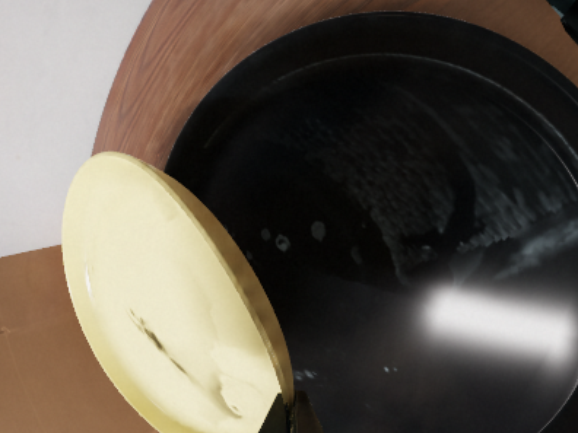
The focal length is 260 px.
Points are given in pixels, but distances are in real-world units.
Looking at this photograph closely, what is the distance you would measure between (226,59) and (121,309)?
0.640 ft

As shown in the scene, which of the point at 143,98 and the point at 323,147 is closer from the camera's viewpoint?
the point at 323,147

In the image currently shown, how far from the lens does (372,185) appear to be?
0.121 meters

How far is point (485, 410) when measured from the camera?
3.48 inches

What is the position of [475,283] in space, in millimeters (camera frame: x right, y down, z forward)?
(86, 30, 96)

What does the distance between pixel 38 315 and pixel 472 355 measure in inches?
32.19

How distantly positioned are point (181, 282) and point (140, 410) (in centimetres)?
13.6

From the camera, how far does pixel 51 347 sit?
1.287ft

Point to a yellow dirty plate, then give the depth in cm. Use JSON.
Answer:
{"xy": [167, 280], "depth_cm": 10.8}

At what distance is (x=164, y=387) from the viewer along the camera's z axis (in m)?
0.134

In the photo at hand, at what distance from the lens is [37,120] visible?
0.271 m

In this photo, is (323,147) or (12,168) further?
(12,168)

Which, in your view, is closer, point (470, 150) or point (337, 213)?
point (470, 150)

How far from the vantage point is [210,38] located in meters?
0.182

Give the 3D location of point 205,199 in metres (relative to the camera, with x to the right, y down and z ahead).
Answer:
(-0.065, -0.014, 0.195)

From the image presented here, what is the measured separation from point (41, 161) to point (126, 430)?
64.3 centimetres

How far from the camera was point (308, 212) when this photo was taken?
143mm

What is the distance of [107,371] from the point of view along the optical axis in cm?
14.3
